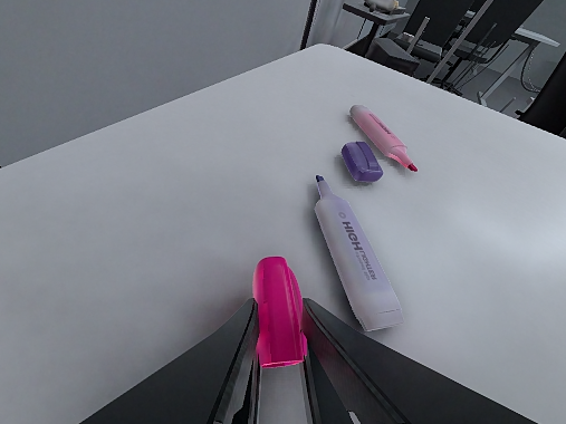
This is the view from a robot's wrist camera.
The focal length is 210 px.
> Please tell me the depth of the spot at (511, 222) as seen from the camera.
About 0.206m.
> What is the distance between the camera and the pink cap located at (285, 290)?
About 0.072m.
> The purple highlighter located at (331, 212): less than 0.08m from camera? (Y/N)
N.
> How much farther from the camera is the pink highlighter located at (383, 132) than the purple cap located at (356, 161)?
About 0.047m.
> Say the depth of the spot at (295, 35).
About 1.205m.
> Is the spot at (355, 70) or the spot at (90, 142) the nearer one?
The spot at (90, 142).
> Can you tell how far the spot at (130, 249) is from the camera?
About 0.099m.
